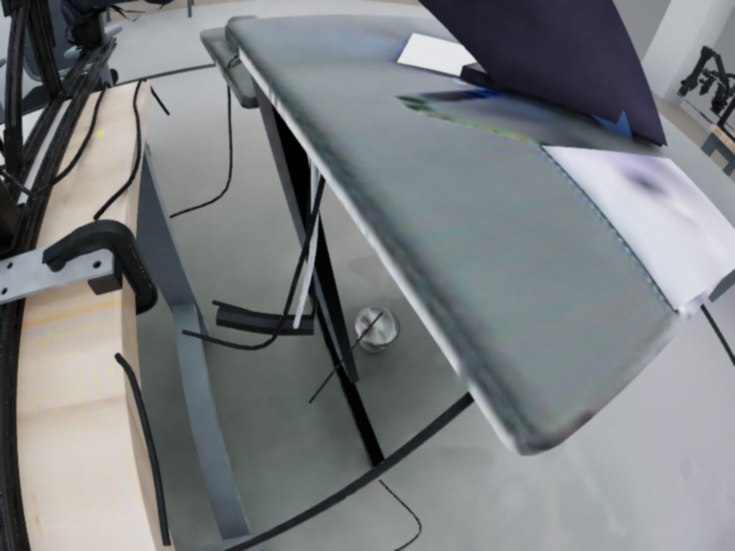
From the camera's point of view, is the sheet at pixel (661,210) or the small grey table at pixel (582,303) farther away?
sheet
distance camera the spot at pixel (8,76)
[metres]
0.269
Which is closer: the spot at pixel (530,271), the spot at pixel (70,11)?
spot at pixel (530,271)
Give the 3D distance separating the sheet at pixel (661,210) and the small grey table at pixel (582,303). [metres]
0.162
